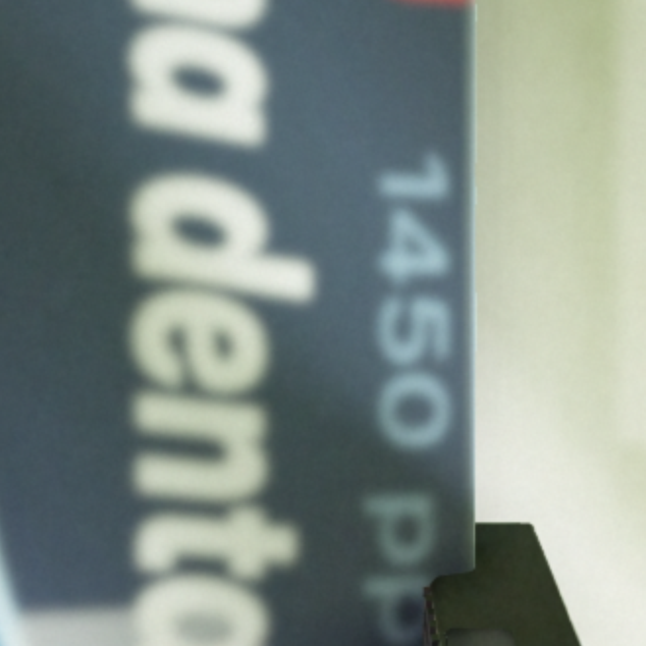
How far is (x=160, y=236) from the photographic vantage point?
0.238ft

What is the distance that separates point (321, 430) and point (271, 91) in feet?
0.069

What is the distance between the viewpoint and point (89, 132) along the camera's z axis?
72 millimetres

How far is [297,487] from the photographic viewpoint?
74 mm

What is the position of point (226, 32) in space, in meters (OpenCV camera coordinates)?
(-0.006, -0.017, 0.075)

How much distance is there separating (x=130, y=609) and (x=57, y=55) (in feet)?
0.108

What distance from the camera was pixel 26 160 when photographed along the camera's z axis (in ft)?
0.232

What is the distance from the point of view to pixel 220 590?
0.072 metres

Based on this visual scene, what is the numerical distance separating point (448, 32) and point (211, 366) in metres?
0.026

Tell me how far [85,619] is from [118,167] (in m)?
0.027

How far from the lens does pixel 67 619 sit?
0.070 m

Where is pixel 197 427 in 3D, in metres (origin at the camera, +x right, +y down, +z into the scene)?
(-0.008, 0.006, 0.073)

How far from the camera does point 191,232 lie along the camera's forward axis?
7.3cm

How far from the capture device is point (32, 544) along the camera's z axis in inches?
2.73

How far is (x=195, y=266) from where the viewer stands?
73 mm

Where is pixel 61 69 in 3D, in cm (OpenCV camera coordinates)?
(-1.5, -1.5, 7.2)
